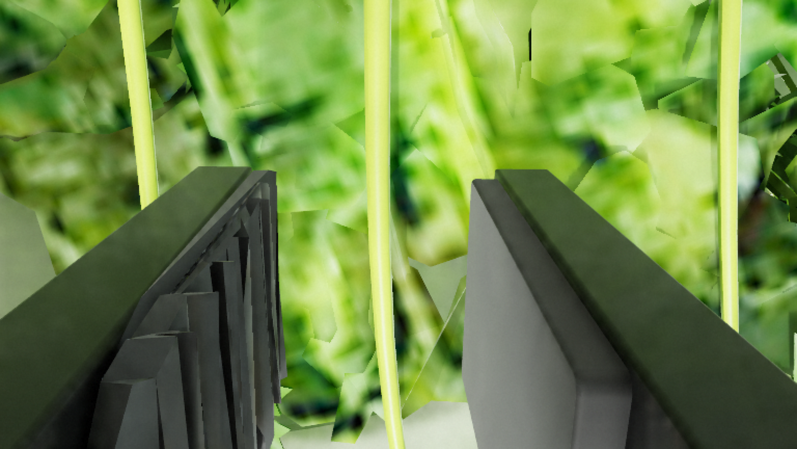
<question>offset fingertips→the herb sprig @ (726, 37), gripper frame, all three axes
Roughly is fine.</question>
<answer>2 in right, then 1 in up, then 1 in forward.</answer>
<question>quick one: wrist camera frame, up or down for the fingers to point at the green herb stem @ (140, 137)</question>
<answer>Up.</answer>
<question>Do you need to move left to be aligned with the green herb stem @ (140, 137)? Return a boolean.</question>
<answer>True</answer>
<question>What's the depth to the green herb stem @ (140, 137)? Roughly is fine.</question>
<answer>4 in.</answer>
<question>Report fingertip-to-point (584, 57) range. Roughly is fine.</question>
<answer>2 in.</answer>
